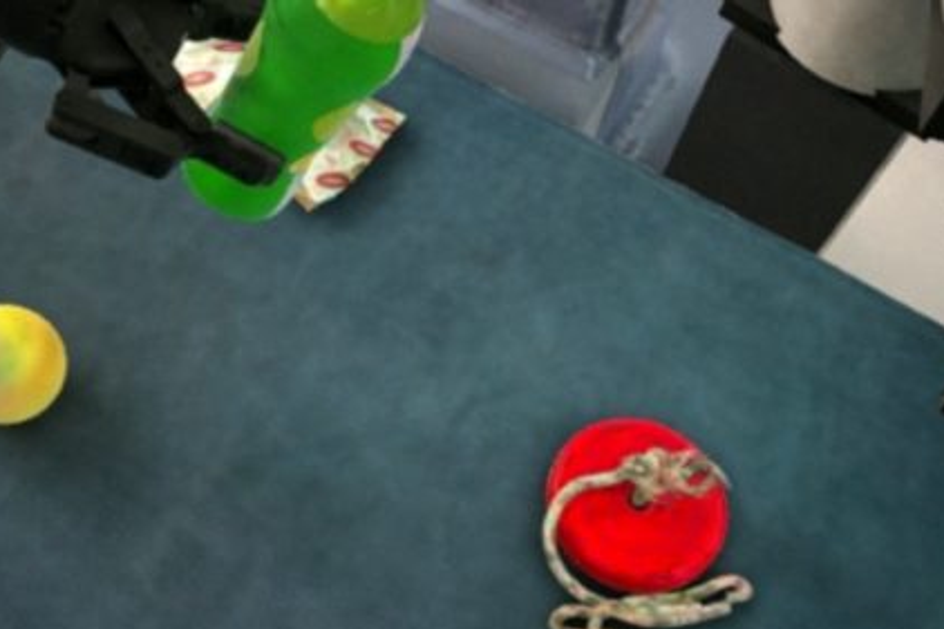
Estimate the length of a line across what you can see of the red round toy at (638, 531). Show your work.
Physical span ≈ 9.8 cm
Edges: (544, 531), (724, 531)
Span in pixels = 724 - 544 = 180 px
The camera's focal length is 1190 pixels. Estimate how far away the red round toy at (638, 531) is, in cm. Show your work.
Depth = focal length * physical span / span in pixels = 1190 * 9.8 / 180 = 64.8 cm
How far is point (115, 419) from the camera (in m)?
0.66
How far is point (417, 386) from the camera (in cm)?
68.8
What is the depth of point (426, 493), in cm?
65.5
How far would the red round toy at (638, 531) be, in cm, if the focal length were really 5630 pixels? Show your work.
Depth = focal length * physical span / span in pixels = 5630 * 9.8 / 180 = 306.5 cm
